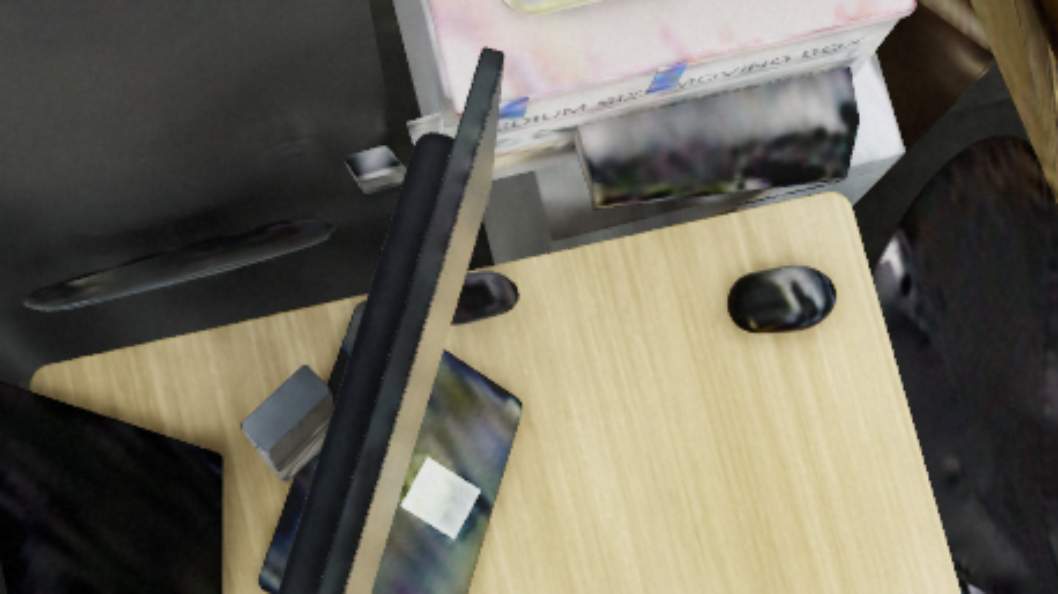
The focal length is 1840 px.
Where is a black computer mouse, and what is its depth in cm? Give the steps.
Pixel: (775, 310)
Opposite edges: (727, 300), (836, 300)
Apparent size = 836 − 727 = 109 px
Actual size ≈ 9.6 cm
Distance from the camera = focal length × actual size / apparent size = 1840 × 9.6 / 109 = 162.1 cm
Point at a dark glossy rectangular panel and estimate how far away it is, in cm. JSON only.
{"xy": [444, 447], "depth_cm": 161.9}
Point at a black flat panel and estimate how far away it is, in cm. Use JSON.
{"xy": [79, 481], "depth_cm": 159.2}
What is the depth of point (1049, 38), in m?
1.932
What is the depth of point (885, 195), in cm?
243.5
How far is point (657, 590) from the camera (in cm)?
161.3
